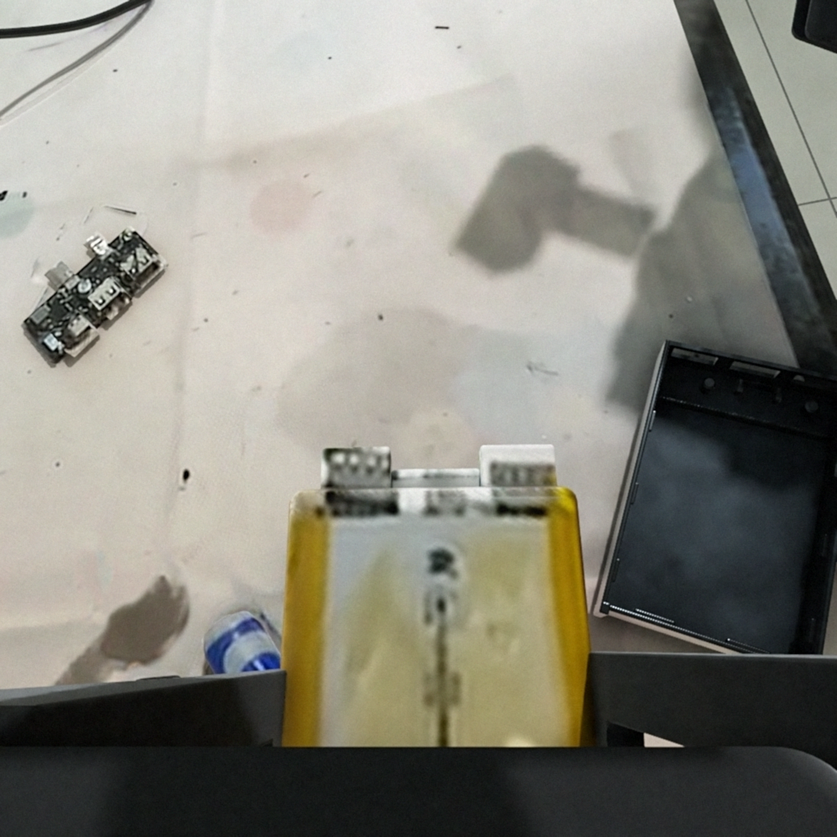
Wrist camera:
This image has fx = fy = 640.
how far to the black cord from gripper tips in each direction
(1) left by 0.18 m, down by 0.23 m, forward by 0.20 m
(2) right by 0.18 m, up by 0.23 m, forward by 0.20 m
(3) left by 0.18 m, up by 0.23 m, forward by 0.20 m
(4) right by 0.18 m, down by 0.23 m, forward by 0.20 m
3
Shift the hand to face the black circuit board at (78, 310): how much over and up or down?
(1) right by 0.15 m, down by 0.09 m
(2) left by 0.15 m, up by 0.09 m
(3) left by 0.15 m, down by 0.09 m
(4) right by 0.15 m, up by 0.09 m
2
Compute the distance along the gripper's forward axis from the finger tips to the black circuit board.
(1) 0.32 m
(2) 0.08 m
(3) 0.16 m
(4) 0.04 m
3
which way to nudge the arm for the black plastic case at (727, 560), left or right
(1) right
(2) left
1
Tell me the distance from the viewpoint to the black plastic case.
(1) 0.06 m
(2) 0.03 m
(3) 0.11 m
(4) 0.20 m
4
